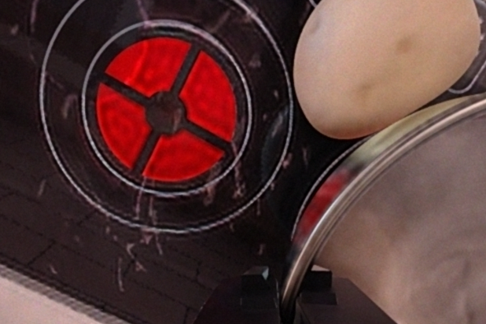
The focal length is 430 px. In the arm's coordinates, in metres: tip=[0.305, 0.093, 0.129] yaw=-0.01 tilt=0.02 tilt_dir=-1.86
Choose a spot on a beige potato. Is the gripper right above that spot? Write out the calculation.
Beige potato: pixel (377, 45)
Where the gripper would land: (266, 210)
Gap right in the picture ≈ 0.027 m
Gap up in the picture ≈ 0.057 m
Picture right, in the arm's axes = (cos(yaw), sin(yaw)) = (cos(-0.01), sin(-0.01)) = (1.000, -0.010)
Picture up, in the arm's axes = (-sin(yaw), cos(yaw)) = (0.010, 1.000)
Move = gap right · picture right + gap up · picture up = 0.027 · (1.000, -0.010) + 0.057 · (0.010, 1.000) = (0.028, 0.057) m
Target = tip + move = (0.305, 0.093) + (0.028, 0.057) = (0.333, 0.150) m
Length of the move = √(0.028² + 0.057²) = 0.064 m
Lined up (within 0.02 m)? 0.064 ≥ 0.02, so no
